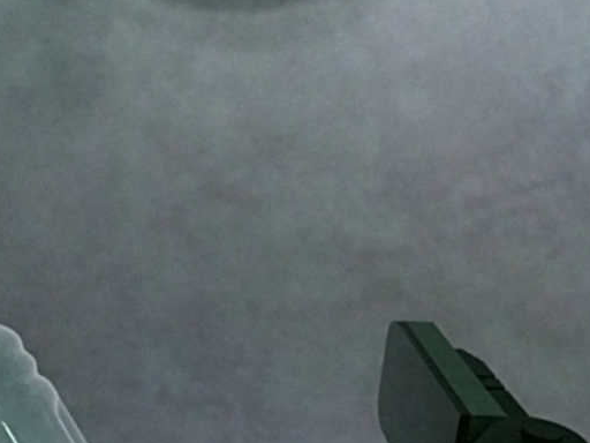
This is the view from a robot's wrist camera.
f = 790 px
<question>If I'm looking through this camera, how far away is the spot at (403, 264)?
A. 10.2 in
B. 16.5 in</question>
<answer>A</answer>
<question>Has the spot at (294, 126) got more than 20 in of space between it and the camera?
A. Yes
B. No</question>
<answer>B</answer>
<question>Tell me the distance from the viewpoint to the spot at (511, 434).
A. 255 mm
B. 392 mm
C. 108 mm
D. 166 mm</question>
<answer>C</answer>
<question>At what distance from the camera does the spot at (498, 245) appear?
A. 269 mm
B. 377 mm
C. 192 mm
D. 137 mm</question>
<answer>A</answer>
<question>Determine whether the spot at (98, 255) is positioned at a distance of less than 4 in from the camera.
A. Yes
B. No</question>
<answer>B</answer>
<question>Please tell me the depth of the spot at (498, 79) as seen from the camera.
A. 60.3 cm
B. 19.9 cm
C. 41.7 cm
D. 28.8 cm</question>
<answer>D</answer>
